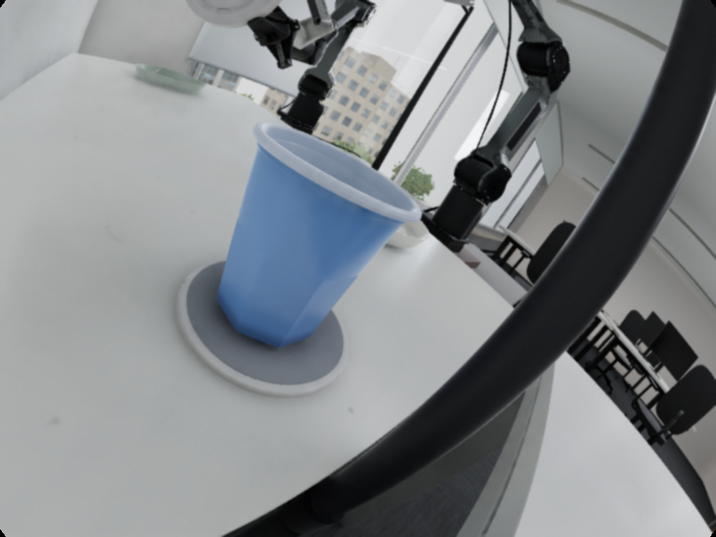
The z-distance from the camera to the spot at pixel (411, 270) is 30 cm.
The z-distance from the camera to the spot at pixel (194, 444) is 8 cm.
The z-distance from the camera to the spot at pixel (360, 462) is 10 cm.
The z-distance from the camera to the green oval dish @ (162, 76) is 44 cm.
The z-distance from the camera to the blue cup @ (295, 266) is 10 cm.
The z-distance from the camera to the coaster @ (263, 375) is 11 cm.
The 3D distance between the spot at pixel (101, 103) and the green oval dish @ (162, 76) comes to 27 cm.
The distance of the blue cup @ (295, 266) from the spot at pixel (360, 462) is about 8 cm.
